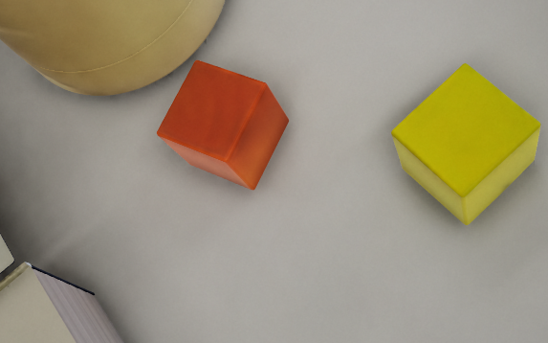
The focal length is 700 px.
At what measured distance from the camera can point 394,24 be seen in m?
0.255

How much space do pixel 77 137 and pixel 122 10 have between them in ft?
0.216

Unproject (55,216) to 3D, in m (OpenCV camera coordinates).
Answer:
(-0.084, 0.017, 0.267)

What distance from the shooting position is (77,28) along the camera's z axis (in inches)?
9.15

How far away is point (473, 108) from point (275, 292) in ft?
0.287

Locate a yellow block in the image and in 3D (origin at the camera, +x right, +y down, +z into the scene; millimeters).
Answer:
(465, 135), at (55, -10, 199)

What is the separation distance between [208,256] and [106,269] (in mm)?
40

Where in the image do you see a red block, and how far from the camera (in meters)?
(230,107), 0.227 meters

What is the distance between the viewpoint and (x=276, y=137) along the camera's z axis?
247 mm

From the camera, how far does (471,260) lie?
0.715 feet

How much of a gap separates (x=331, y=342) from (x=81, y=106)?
0.456 ft

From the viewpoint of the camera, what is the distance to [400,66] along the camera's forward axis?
24.8 cm

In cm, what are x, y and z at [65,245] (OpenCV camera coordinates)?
(-7.8, 2.8, 26.1)

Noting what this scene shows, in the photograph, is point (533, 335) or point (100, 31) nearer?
point (533, 335)

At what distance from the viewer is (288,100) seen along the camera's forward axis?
25.6 centimetres

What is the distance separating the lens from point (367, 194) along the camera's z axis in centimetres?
23.5

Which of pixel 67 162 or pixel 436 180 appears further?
pixel 67 162

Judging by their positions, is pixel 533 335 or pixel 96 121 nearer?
pixel 533 335

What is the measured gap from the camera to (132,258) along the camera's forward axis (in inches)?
9.90
